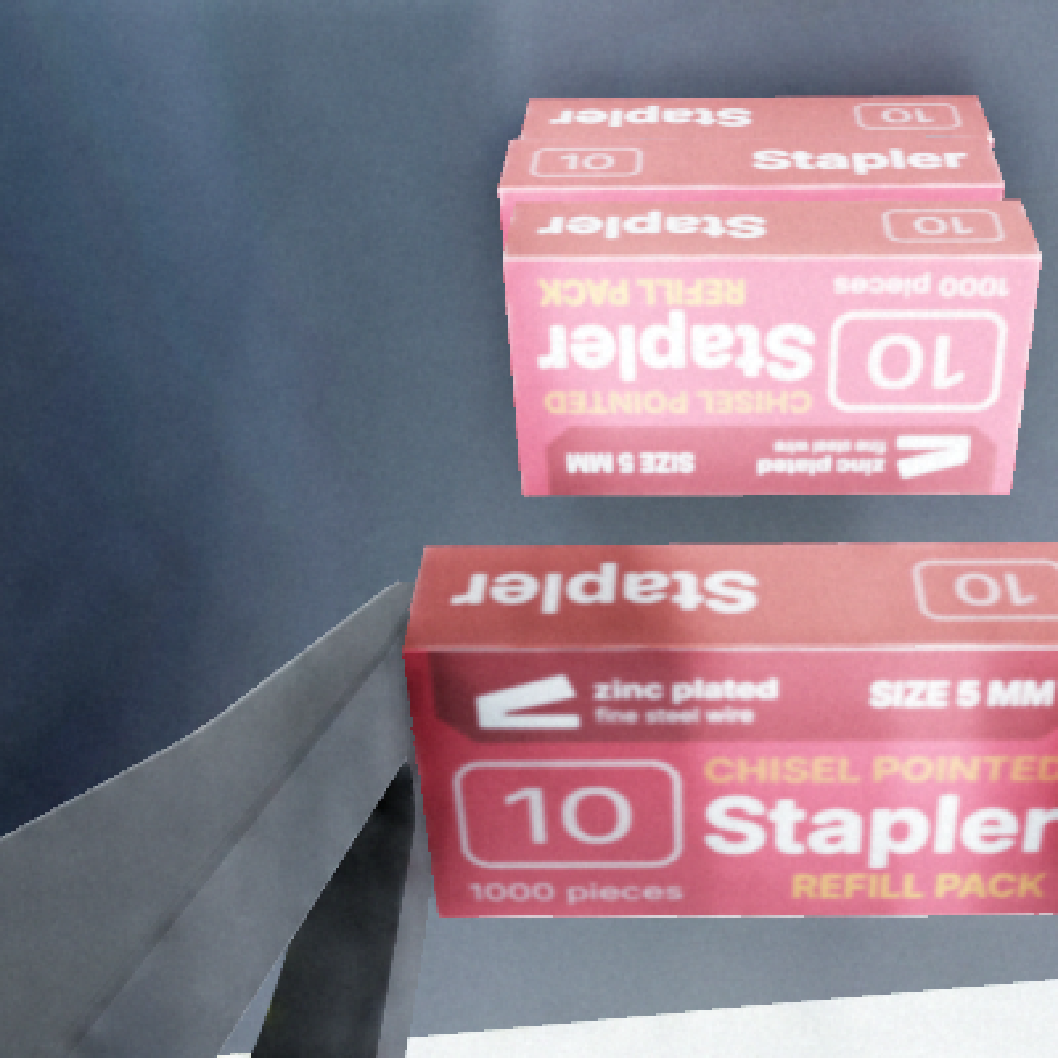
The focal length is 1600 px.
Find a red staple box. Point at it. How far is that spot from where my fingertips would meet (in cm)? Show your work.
Where the fingertips would meet: at (757, 647), depth ≈ 12.6 cm
Red staple box: at (609, 704), depth ≈ 11.3 cm
Ahead = object depth - fingertip depth = 11.3 - 12.6 = -1.3 cm
Right of the fingertips ≈ -1.1 cm
Down from the fingertips ≈ 0.3 cm
Straight-line distance = √(ahead² + right² + down²) = √((-1.3)² + (-1.1)² + 0.3²) = 1.7 cm
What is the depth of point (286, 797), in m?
0.084
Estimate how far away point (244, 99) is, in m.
0.181
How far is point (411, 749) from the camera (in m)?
0.114
